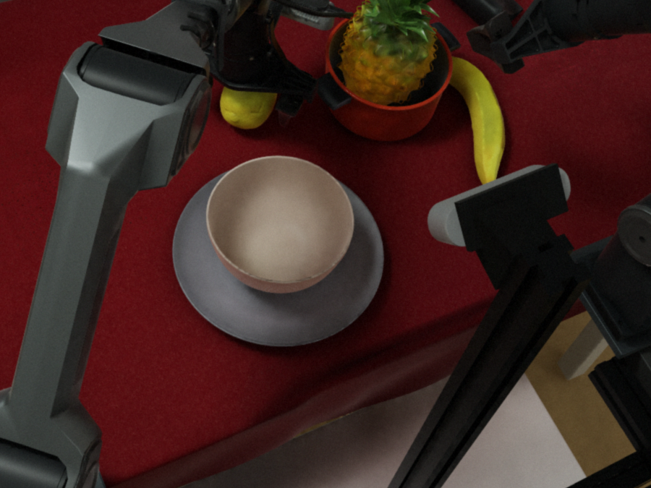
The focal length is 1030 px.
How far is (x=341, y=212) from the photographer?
3.470 ft

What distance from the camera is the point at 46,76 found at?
3.876 feet

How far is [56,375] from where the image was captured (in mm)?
712

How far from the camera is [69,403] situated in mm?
736

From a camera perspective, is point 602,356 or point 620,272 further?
point 602,356

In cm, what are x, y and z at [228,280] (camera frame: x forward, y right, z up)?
(106.6, -10.0, -3.8)

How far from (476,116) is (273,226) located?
0.920 ft

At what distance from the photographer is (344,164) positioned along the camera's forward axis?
3.829 feet

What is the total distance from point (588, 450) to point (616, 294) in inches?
35.27

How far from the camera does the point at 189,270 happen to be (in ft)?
3.47

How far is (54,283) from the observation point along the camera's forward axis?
2.293 ft

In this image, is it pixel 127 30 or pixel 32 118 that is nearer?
pixel 127 30

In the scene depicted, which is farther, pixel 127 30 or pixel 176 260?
pixel 176 260

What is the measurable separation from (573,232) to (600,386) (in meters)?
0.19

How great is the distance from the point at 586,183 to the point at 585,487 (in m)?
0.36

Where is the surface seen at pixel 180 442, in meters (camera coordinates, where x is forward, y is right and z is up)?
(0.989, -0.139, -0.190)

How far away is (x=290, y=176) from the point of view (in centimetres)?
107.7
